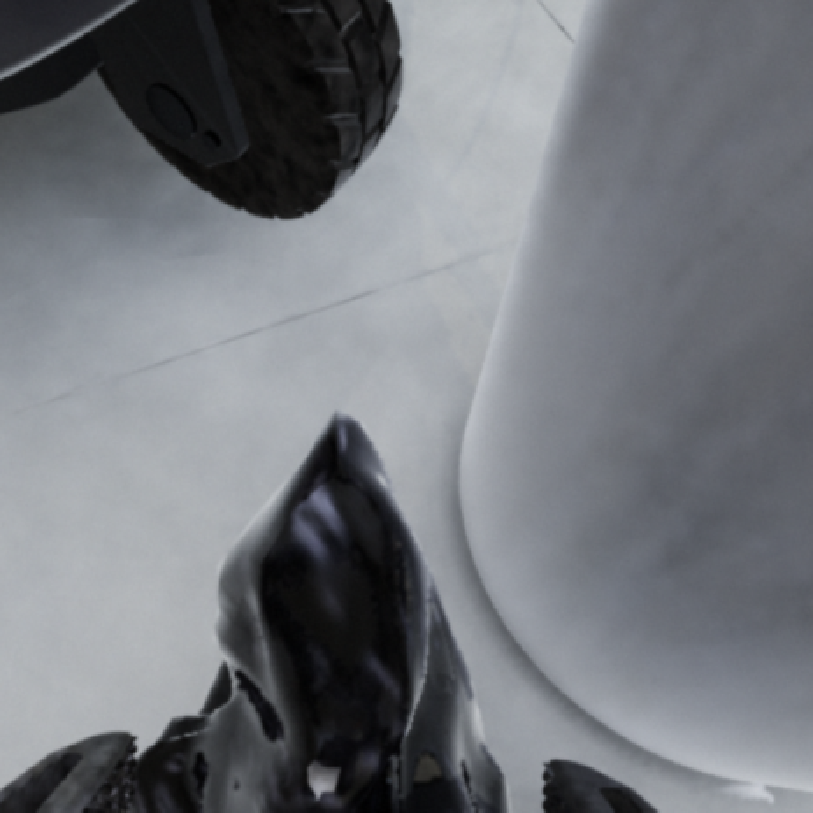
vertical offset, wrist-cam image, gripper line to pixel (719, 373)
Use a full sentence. To bring the jaws onto pixel (719, 373) vertically in the wrist view, the gripper should travel 5.2 centimeters up.
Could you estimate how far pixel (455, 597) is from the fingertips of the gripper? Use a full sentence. Pixel (455, 597) is located 18.1 centimeters from the end effector's fingertips.
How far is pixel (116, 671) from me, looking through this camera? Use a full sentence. Pixel (116, 671) lies at roughly 25.3 centimeters from the camera.
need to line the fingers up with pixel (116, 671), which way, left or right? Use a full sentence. Pixel (116, 671) lies to the gripper's left.
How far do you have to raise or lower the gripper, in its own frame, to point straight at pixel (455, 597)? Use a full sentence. In the tool frame, the vertical correction needed to align with pixel (455, 597) is 3.4 centimeters down.
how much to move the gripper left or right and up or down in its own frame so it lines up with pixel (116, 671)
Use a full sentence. The in-plane displacement from the gripper axis to pixel (116, 671) amounts to 8.1 centimeters left and 5.7 centimeters down.
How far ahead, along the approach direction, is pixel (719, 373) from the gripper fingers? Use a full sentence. Projected onto the approach axis, the distance from the fingertips to pixel (719, 373) comes to 0.8 centimeters.
